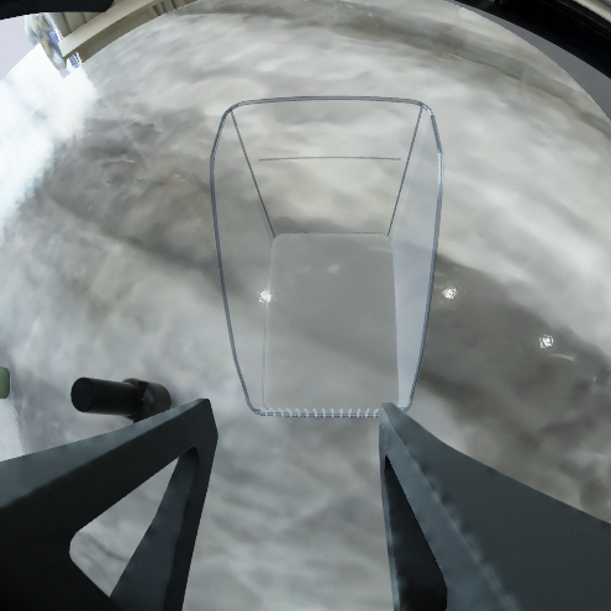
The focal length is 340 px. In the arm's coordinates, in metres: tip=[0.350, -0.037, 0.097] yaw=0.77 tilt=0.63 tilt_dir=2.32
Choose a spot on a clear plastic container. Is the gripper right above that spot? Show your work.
Clear plastic container: pixel (290, 211)
Going straight down, the gripper lands at: (315, 414)
Gap right in the image ~ -0.020 m
Gap up in the image ~ 0.126 m
Image right, in the arm's axes = (cos(yaw), sin(yaw)) = (cos(0.77), sin(0.77)) = (0.718, 0.696)
Image up, in the arm's axes = (-sin(yaw), cos(yaw)) = (-0.696, 0.718)
Move = gap right * image right + gap up * image up = -0.020 * (0.718, 0.696) + 0.126 * (-0.696, 0.718) = (-0.102, 0.077) m
New position = tip + move = (0.350, -0.037) + (-0.102, 0.077) = (0.248, 0.040) m
Length of the move = sqrt((-0.102)**2 + 0.077**2) = 0.128 m
Lined up (within 0.02 m)? 0.128 >= 0.02, so no
